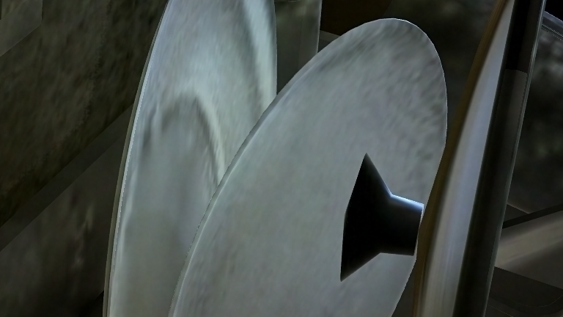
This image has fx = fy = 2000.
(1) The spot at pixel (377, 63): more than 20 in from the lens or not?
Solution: yes
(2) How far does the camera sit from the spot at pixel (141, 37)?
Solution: 44.4 in
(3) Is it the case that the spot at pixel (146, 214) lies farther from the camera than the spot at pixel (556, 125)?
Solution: no
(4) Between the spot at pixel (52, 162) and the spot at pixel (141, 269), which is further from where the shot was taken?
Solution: the spot at pixel (52, 162)
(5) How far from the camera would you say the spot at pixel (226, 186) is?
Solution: 29.0 in
